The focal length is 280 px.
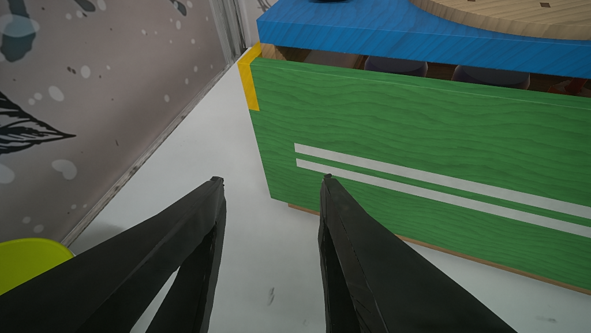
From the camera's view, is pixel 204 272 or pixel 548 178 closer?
pixel 204 272

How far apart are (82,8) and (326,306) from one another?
0.362 metres

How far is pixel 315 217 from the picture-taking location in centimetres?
24.8

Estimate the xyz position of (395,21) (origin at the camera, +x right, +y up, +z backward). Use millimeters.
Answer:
(43, 63, -123)

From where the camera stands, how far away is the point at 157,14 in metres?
0.371

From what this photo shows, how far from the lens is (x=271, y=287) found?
0.692 ft

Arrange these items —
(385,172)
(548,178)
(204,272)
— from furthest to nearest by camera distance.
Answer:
(385,172), (548,178), (204,272)

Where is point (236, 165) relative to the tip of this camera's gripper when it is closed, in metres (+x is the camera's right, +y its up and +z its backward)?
(-0.053, 0.010, -0.199)

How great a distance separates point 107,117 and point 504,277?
415mm

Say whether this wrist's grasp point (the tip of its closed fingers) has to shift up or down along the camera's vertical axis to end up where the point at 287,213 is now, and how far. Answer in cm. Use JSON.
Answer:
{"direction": "down", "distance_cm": 3.2}

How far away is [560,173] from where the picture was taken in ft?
0.409

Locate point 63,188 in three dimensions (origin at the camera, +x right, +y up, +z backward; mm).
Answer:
(-246, -23, -300)

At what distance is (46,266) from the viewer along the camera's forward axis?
201 millimetres

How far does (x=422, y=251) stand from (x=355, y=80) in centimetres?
15.6

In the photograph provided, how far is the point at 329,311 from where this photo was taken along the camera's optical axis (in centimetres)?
7.8

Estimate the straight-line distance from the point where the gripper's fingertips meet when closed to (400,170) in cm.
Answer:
9.1

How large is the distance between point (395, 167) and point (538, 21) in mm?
84

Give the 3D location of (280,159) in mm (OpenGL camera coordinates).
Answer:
(-10, 5, -194)

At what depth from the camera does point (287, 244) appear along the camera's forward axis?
23.3 cm

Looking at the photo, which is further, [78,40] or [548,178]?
[78,40]

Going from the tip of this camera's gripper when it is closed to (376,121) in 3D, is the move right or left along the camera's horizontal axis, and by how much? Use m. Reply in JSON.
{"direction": "right", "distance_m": 0.049}

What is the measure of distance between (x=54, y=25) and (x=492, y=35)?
1.148ft

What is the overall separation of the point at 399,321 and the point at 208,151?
303mm

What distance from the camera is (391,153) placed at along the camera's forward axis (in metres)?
0.153

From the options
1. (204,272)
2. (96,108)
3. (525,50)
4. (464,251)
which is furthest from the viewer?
(96,108)

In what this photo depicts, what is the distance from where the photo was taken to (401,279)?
1.77 inches
